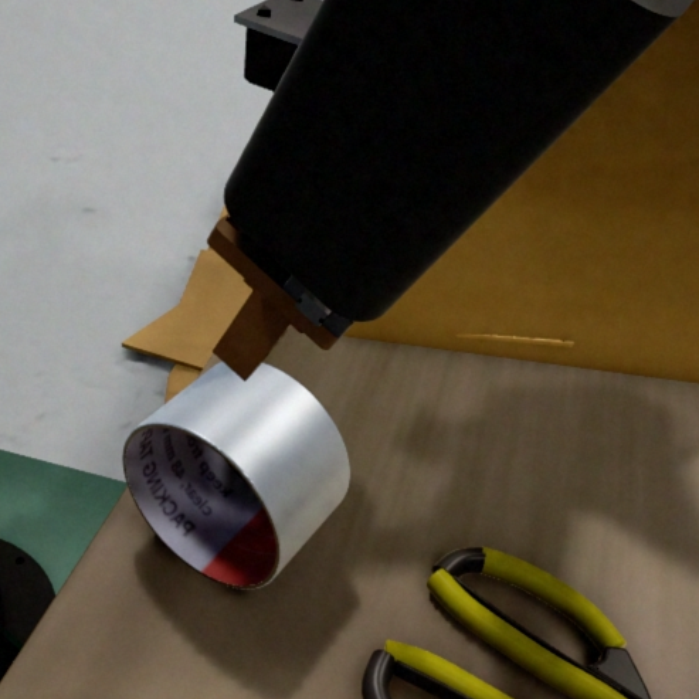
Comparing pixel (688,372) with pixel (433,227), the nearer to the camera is pixel (433,227).
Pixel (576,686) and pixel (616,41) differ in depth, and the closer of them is pixel (616,41).
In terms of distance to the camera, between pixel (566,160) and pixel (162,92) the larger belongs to pixel (162,92).
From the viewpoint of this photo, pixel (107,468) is 1384 millimetres away.
